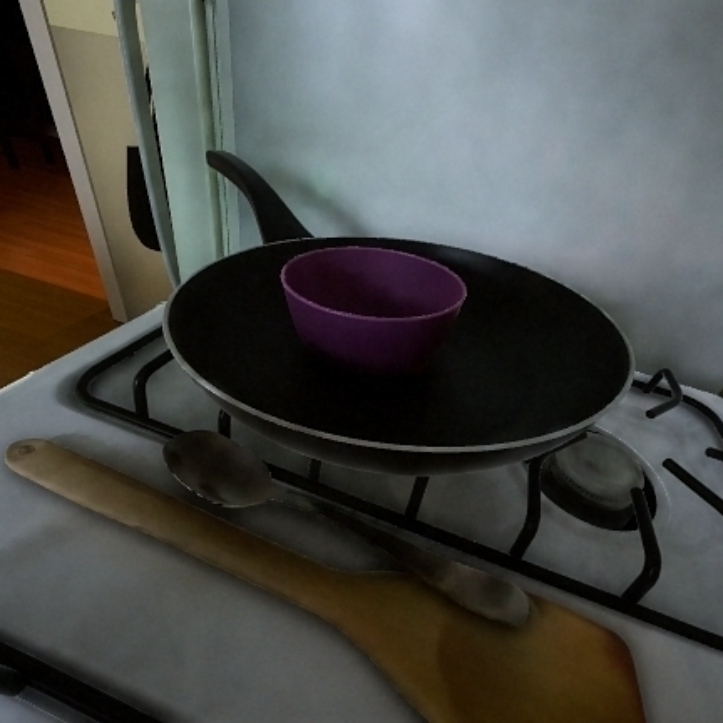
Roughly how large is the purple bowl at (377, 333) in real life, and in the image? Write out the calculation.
Real size ~ 10.0 cm
Edge pixels: (289, 310), (460, 310)
Size in pixels = 460 - 289 = 171 px
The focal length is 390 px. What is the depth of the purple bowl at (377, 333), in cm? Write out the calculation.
Depth = focal length * real size / size in pixels = 390 * 10.0 / 171 = 22.8 cm
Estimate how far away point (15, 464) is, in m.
0.19
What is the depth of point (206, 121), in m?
0.46
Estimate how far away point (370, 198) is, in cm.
45.3
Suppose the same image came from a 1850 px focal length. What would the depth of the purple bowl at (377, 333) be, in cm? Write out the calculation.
Depth = focal length * real size / size in pixels = 1850 * 10.0 / 171 = 108.2 cm
